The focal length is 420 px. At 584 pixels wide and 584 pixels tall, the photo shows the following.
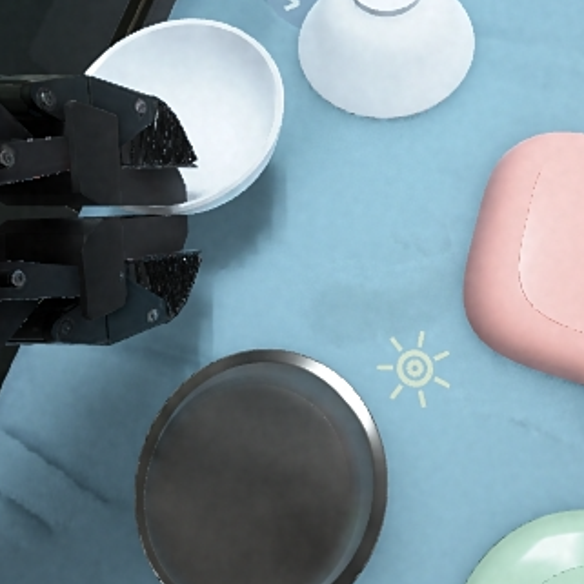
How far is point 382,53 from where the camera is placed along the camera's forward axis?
213mm

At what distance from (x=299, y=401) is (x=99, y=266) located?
0.356 feet

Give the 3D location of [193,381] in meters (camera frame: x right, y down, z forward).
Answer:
(-0.048, 0.044, 0.227)

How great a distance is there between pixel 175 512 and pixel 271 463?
46 mm

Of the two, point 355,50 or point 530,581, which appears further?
point 355,50

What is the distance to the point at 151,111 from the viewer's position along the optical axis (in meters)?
0.147

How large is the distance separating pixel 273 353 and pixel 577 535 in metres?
0.159

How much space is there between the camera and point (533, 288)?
17.8 cm

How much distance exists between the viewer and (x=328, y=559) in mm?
183

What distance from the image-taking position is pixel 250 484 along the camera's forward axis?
19.5 cm

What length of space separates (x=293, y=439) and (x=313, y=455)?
11 mm

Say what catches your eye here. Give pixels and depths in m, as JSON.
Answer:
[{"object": "white bowl", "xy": [406, 33], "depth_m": 0.207}, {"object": "metal dish", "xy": [284, 444], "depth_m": 0.195}]

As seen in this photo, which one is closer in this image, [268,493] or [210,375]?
[268,493]

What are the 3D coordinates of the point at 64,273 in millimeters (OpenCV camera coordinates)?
(-56, -5, 114)

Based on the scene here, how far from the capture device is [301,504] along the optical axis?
18.9cm

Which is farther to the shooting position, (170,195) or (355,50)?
(355,50)

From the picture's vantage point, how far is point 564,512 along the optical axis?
0.599ft

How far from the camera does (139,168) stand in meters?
0.143
